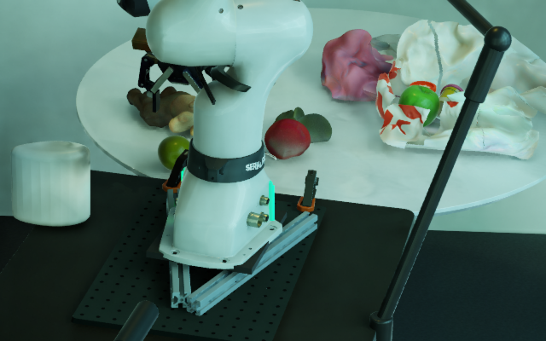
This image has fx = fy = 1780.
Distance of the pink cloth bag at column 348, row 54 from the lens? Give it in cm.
~357 centimeters
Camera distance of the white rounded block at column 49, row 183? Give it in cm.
~290 centimeters
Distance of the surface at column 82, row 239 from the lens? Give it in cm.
~291 centimeters
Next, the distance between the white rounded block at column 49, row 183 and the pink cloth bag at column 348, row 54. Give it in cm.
~89 centimeters
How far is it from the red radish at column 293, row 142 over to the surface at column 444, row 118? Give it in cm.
~30 centimeters
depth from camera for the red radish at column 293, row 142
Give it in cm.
~326 centimeters
